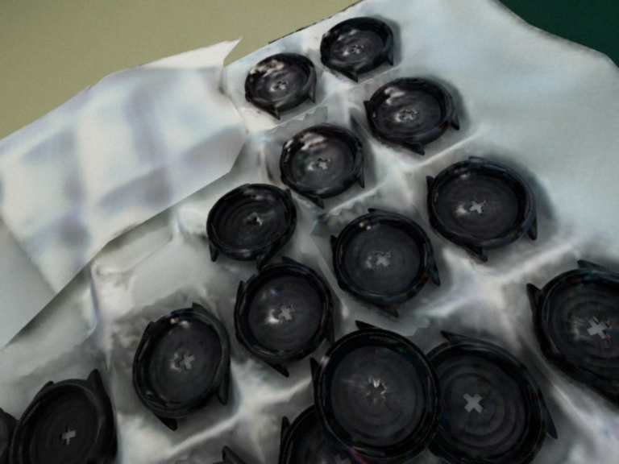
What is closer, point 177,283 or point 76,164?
point 177,283

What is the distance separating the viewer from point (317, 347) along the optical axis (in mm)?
152

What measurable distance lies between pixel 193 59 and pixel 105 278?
0.16 m

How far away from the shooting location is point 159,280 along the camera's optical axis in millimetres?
183

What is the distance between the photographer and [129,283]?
0.619ft

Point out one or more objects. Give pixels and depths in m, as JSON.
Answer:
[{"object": "white sheet", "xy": [124, 168], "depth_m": 0.212}, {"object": "black component", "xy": [336, 391], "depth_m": 0.137}]

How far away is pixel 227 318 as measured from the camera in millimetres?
164

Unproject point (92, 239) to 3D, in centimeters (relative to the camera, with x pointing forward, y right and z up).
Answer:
(19.3, -11.8, -0.4)

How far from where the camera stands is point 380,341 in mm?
140

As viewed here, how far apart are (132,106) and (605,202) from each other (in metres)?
0.26

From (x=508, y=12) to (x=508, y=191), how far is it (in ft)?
0.39

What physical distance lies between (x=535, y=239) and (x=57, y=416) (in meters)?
0.23

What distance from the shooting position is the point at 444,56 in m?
0.20

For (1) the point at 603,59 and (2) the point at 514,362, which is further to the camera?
(1) the point at 603,59

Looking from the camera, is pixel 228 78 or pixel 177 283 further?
pixel 228 78

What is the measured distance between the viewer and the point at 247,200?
0.637 ft

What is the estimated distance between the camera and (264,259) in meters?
0.17

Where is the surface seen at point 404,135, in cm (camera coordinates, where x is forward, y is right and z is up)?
(18.5, 4.9, 5.0)
